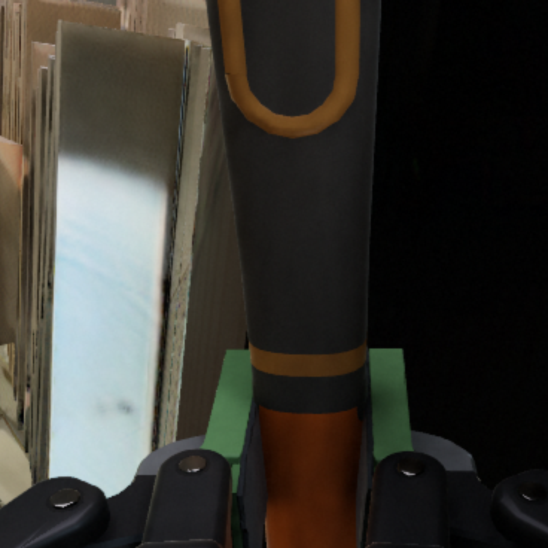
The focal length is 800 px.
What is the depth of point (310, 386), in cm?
14.1
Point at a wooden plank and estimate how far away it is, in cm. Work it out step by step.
Pixel: (99, 332)
Endpoints: (53, 258), (169, 260)
Size in the image = sqrt((169 - 53)^2 + (260 - 258)^2) = 116 px
Real size ≈ 8.9 cm
Depth = focal length * real size / size in the image = 800 * 8.9 / 116 = 61.4 cm
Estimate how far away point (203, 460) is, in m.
0.13
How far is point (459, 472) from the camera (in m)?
0.14
